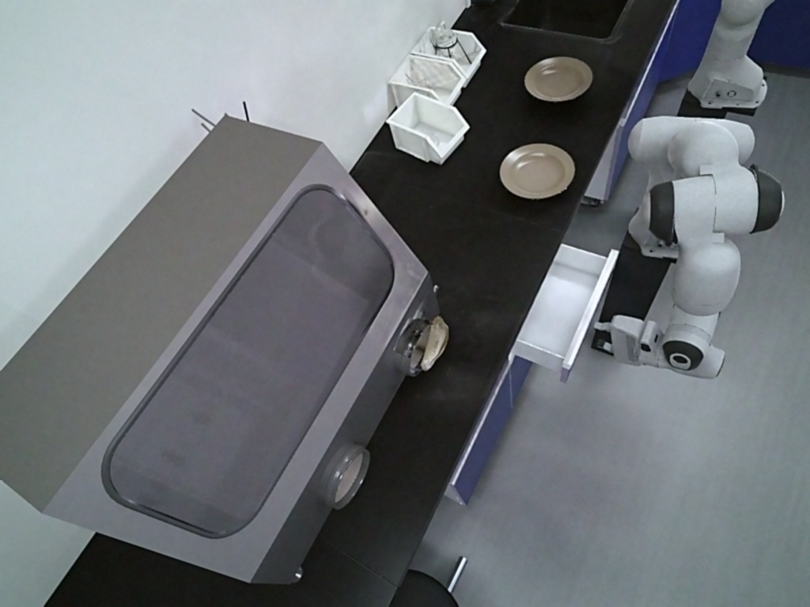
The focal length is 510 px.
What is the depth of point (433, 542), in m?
1.879
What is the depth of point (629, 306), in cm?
172.9
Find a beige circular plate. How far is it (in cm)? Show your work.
Position in the image: (558, 171)
Opposite edges: (499, 171), (575, 171)
Apparent size = 575 - 499 = 76 px
True size ~ 22.7 cm
Distance from the camera = focal length * true size / apparent size = 510 * 22.7 / 76 = 152.3 cm
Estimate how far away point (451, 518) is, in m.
1.908
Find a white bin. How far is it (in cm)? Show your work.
Position in the image: (433, 121)
Opposite edges: (393, 113), (460, 143)
Apparent size = sqrt((460 - 393)**2 + (143 - 113)**2) = 73 px
True size ~ 24.7 cm
Distance from the camera = focal length * true size / apparent size = 510 * 24.7 / 73 = 172.6 cm
